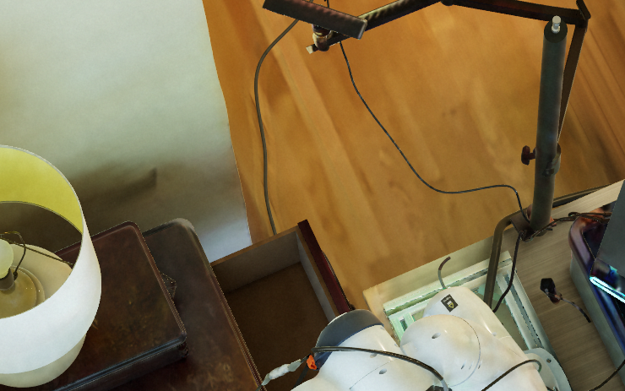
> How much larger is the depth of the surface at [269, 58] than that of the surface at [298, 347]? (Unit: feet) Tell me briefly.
About 3.0 feet further away.
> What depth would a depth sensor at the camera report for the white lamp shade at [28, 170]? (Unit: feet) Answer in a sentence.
It's 12.7 feet away.
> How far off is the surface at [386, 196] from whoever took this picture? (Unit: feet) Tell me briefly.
17.6 feet from the camera.
